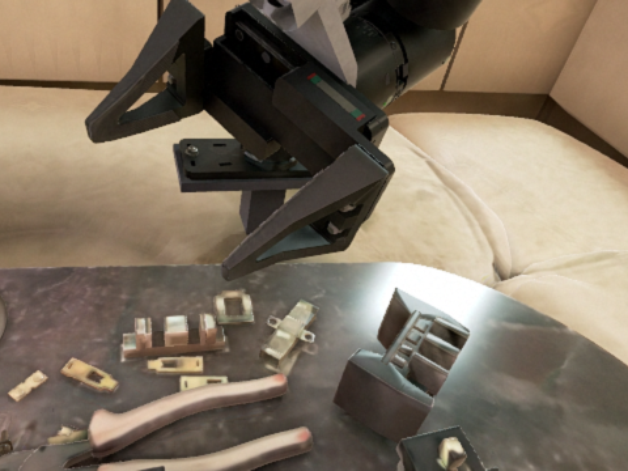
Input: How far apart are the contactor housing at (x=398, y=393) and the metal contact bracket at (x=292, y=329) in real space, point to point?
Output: The real-world distance between the contactor housing at (x=398, y=393) and the metal contact bracket at (x=292, y=329) is approximately 10.9 cm.
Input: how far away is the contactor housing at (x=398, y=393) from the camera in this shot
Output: From where the picture was taken, the contactor housing at (x=398, y=393) is about 32.8 cm away.
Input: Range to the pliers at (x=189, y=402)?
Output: The distance from the camera to the pliers at (x=189, y=402) is 34.5 cm.
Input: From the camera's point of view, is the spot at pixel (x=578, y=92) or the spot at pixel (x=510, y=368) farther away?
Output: Measured from the camera, the farther of the spot at pixel (x=510, y=368) and the spot at pixel (x=578, y=92) is the spot at pixel (x=578, y=92).
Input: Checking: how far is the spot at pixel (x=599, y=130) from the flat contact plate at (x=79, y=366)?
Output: The distance separating the spot at pixel (x=599, y=130) and the flat contact plate at (x=79, y=366) is roughly 113.2 cm.
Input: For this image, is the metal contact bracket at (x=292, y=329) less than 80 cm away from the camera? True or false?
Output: true
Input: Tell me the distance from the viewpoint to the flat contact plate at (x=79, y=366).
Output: From where the picture was taken, the flat contact plate at (x=79, y=366) is about 35.9 cm away.
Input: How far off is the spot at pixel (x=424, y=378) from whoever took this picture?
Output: The z-distance from the camera to the spot at pixel (x=424, y=378) is 34.0 cm.
